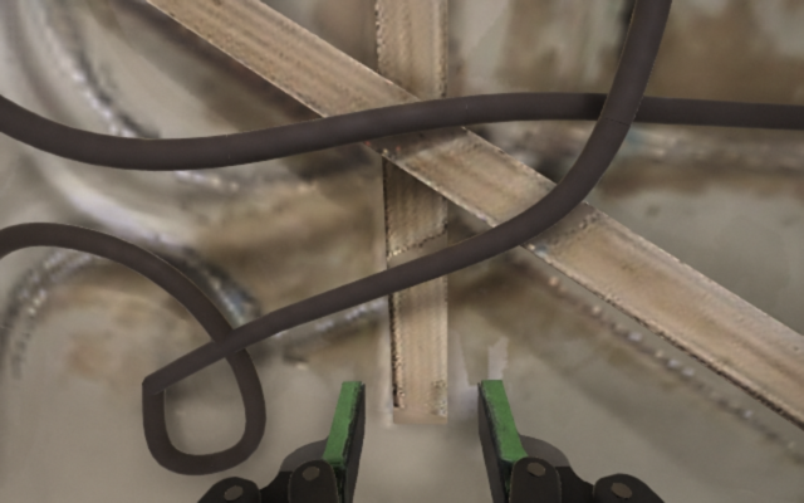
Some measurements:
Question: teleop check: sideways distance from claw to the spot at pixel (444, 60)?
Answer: right by 0.6 centimeters

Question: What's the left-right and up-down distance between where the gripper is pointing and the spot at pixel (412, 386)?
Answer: left by 0.3 centimeters, then up by 0.2 centimeters

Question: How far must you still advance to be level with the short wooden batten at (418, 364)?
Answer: 0.7 centimeters

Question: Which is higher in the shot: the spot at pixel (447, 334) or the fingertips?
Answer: the spot at pixel (447, 334)

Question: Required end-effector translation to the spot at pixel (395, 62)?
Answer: left by 0.9 centimeters, then up by 11.8 centimeters, then forward by 0.6 centimeters

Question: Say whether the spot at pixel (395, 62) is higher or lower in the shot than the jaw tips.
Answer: higher

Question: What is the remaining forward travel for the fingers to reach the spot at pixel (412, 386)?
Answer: 0.7 centimeters

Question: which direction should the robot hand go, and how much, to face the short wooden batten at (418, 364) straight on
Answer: left by 0.1 centimeters, then up by 1.3 centimeters

